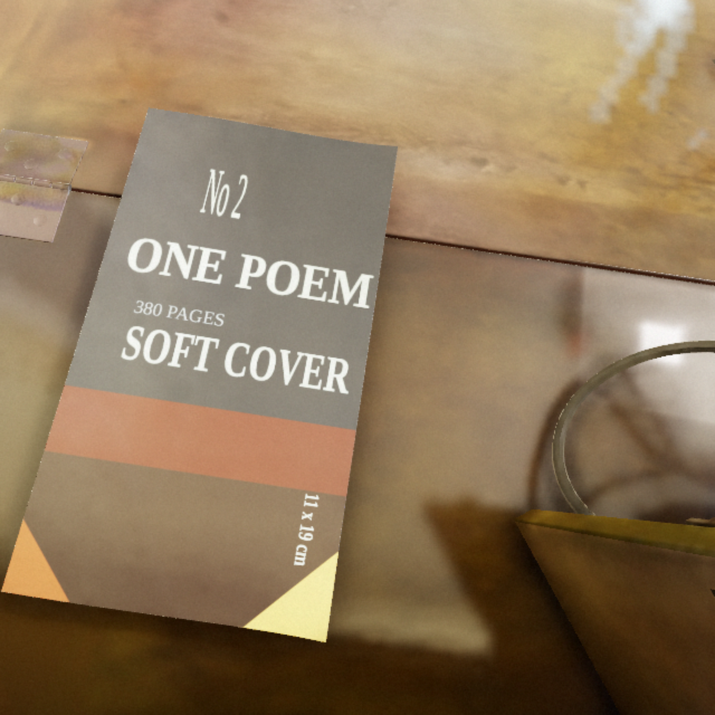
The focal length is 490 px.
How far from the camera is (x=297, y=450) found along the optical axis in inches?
7.04

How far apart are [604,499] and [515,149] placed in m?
0.181

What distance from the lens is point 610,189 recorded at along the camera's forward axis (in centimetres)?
25.7

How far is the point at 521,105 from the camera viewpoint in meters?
0.276

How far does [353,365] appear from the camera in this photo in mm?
188

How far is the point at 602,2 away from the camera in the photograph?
31.8cm

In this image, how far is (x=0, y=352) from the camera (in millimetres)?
213

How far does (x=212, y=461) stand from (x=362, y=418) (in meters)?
0.066

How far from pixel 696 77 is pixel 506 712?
35.3 cm

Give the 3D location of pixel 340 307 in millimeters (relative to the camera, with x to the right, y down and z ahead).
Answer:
(-7, -19, 193)

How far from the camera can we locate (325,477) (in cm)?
17.7

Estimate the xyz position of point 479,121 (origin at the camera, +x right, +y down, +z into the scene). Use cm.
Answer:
(6.7, -12.9, 27.0)

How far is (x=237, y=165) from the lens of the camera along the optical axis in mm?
205

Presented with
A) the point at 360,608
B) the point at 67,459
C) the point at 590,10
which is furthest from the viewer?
the point at 590,10

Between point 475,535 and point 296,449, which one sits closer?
point 296,449

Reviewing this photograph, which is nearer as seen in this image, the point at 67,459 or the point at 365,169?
the point at 67,459

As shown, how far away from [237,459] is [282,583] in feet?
0.146
